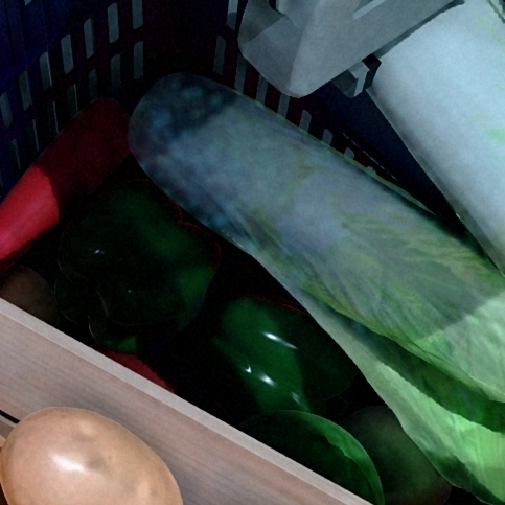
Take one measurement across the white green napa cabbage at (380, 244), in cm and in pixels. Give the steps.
True size ≈ 8.2 cm
Endpoints: (310, 314), (423, 203)
Size in pixels = sqrt((423 - 310)^2 + (314 - 203)^2) = 158 px
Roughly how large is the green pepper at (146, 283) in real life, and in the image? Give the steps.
True size ≈ 8.7 cm
Endpoints: (74, 215), (188, 323)
Size in pixels = sqrt((188 - 74)^2 + (323 - 215)^2) = 157 px
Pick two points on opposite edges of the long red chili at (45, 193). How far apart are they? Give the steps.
True size ≈ 3.2 cm
Endpoints: (23, 174), (68, 214)
Size in pixels = sqrt((68 - 23)^2 + (214 - 174)^2) = 60 px
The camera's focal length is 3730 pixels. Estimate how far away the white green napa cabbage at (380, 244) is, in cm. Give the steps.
Depth = focal length * true size / size in pixels = 3730 * 8.2 / 158 = 193.6 cm
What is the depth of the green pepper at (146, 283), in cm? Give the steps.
Depth = focal length * true size / size in pixels = 3730 * 8.7 / 157 = 206.7 cm
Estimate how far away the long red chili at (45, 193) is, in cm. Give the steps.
Depth = focal length * true size / size in pixels = 3730 * 3.2 / 60 = 198.9 cm
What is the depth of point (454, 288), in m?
1.907
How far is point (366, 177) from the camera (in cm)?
194.1
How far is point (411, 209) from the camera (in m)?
1.931
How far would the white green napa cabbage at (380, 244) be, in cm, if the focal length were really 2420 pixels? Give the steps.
Depth = focal length * true size / size in pixels = 2420 * 8.2 / 158 = 125.6 cm
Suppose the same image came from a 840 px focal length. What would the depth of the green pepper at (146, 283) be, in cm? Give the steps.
Depth = focal length * true size / size in pixels = 840 * 8.7 / 157 = 46.5 cm
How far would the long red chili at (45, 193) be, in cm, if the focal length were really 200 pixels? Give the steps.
Depth = focal length * true size / size in pixels = 200 * 3.2 / 60 = 10.7 cm
